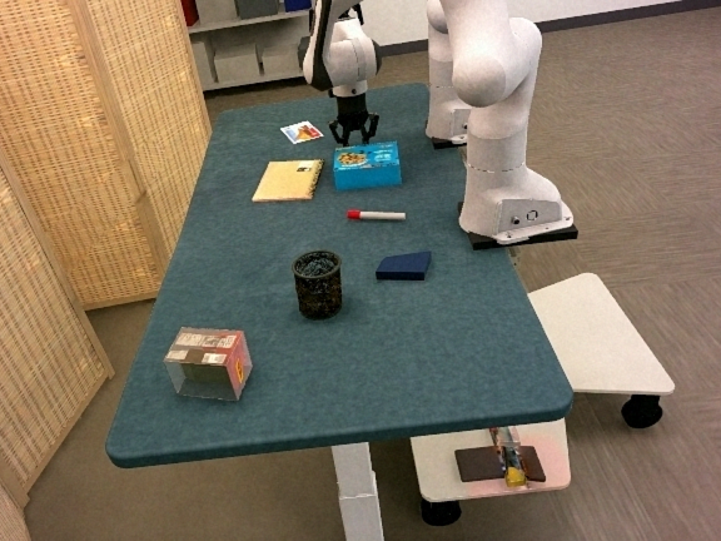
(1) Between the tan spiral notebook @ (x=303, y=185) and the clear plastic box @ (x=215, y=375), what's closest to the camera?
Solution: the clear plastic box
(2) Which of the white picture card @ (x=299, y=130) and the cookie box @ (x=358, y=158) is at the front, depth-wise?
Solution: the cookie box
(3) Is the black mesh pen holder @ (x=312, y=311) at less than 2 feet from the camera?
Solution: no
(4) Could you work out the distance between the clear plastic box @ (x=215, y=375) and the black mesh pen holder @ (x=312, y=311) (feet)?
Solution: 0.8 feet
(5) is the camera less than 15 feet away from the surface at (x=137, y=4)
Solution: yes
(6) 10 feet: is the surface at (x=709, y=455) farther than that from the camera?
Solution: no
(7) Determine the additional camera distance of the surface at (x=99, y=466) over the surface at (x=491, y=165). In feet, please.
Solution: 2.1 feet
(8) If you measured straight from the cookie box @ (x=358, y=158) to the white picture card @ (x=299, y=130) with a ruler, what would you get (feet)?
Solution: 1.3 feet
